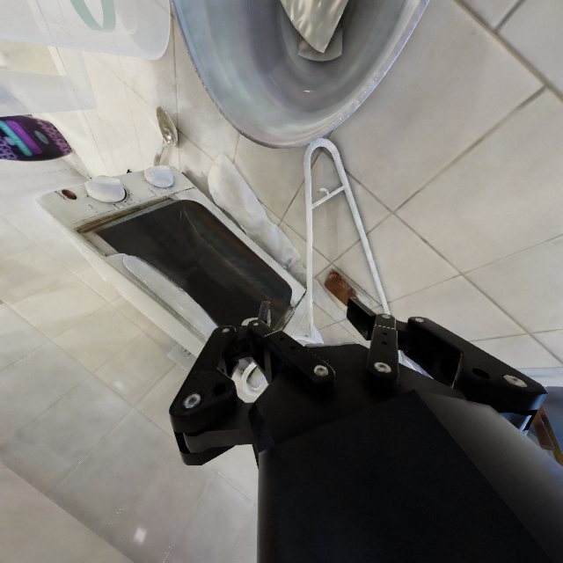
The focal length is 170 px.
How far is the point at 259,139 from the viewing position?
0.151 metres

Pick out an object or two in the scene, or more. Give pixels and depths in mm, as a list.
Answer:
- metal spoon [167,123]: 279 mm
- silver wrapper [307,53]: 150 mm

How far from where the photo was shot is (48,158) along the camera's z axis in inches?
18.70

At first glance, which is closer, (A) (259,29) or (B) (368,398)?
(B) (368,398)

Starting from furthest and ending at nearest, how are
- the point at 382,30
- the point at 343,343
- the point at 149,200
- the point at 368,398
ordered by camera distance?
the point at 149,200 > the point at 382,30 > the point at 343,343 > the point at 368,398

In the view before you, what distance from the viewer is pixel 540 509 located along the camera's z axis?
0.023m

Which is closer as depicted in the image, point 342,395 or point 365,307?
point 342,395

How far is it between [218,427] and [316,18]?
27.0 cm

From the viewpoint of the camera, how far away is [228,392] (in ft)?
0.218

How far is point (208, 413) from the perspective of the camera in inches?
2.43

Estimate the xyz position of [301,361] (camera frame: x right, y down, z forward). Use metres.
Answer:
(0.009, 0.035, 0.075)

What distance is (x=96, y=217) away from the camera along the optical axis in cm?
21.6

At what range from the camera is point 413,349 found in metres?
0.113

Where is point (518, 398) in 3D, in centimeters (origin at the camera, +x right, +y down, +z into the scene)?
(8.8, 4.4, 6.4)

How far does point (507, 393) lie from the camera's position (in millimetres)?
65

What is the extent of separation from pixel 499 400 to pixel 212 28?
0.983 feet

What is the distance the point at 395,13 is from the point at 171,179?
0.305m

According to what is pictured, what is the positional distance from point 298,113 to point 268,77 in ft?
0.153
